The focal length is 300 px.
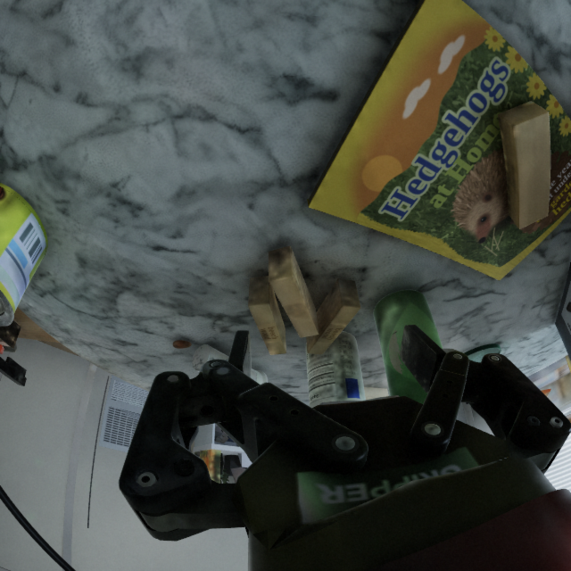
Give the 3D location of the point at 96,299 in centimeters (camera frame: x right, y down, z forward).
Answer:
(-16.7, 1.2, 22.5)

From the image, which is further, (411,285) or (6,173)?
(411,285)

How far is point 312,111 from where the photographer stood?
4.68 inches

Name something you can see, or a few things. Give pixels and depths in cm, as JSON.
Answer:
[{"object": "wooden block", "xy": [525, 124], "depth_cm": 9.0}]

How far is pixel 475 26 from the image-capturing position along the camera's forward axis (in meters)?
0.071

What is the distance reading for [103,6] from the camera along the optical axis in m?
0.067

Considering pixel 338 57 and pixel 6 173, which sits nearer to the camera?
pixel 338 57

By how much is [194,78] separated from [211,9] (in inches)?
1.31

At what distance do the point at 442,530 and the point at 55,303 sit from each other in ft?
1.054

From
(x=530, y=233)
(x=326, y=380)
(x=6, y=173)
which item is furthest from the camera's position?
(x=326, y=380)

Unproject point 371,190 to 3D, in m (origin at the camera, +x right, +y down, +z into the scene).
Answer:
(0.045, -0.049, 0.144)

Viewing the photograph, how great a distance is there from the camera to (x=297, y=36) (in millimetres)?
90

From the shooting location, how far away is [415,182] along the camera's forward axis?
0.139 meters

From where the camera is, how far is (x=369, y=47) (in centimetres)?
9.3

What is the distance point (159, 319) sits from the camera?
0.251 m

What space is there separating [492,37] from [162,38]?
14.3cm

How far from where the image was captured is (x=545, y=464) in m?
0.060

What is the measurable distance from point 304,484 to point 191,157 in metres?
0.145
